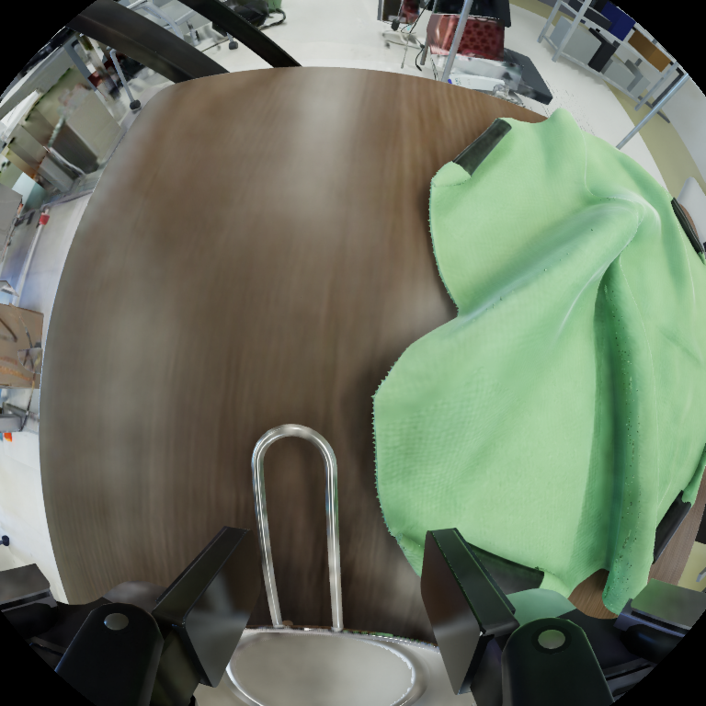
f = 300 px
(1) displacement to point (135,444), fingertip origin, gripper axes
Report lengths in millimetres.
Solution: 81 millimetres to the left, 21 millimetres up and 26 millimetres forward to get there.
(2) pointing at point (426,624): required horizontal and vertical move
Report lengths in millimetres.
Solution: Roughly 34 millimetres to the right and 56 millimetres down.
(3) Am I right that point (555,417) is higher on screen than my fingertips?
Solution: Yes.
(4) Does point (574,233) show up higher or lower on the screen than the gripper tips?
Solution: Point (574,233) is higher in the frame.
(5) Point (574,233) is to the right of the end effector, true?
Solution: yes
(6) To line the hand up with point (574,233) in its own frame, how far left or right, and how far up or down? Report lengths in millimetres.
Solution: To line the gripper up with point (574,233) in its own frame, it should move 80 millimetres to the right and 97 millimetres up.
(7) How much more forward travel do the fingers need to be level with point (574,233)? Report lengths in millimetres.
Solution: Around 6 millimetres forward.
